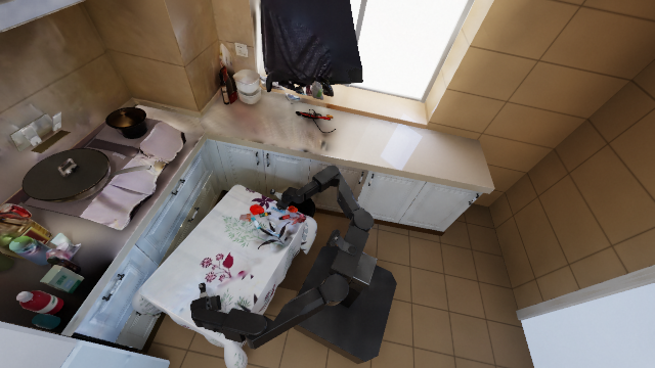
Question: From where the camera stands, is the cabinet drawer at (176, 203) or the point at (454, 233) closer?
Answer: The cabinet drawer at (176, 203) is in front.

Question: From where the camera stands, is the point at (416, 295) or the small black pot at (127, 132) closer?
Answer: The small black pot at (127, 132) is in front.

Question: From where the camera stands, is the point at (221, 357) or the point at (10, 225) closer?
Answer: The point at (10, 225) is in front.

Question: From where the camera stands, is the point at (324, 203) or the point at (281, 155) closer?
Answer: The point at (281, 155) is in front.

